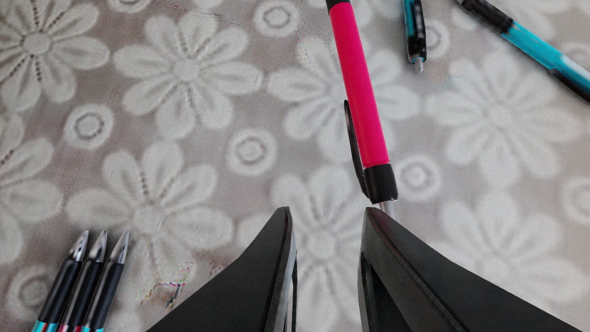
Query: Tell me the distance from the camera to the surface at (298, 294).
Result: 9.3 cm, roughly.
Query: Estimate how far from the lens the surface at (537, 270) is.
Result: The camera is 20.6 cm from the surface at (537, 270).
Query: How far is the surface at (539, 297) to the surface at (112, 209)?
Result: Looks like 25.0 cm.
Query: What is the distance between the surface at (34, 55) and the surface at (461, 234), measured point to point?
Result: Somewhere around 29.0 cm.
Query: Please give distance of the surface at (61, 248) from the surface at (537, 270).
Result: Roughly 27.2 cm.
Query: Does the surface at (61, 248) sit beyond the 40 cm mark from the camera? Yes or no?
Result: No.
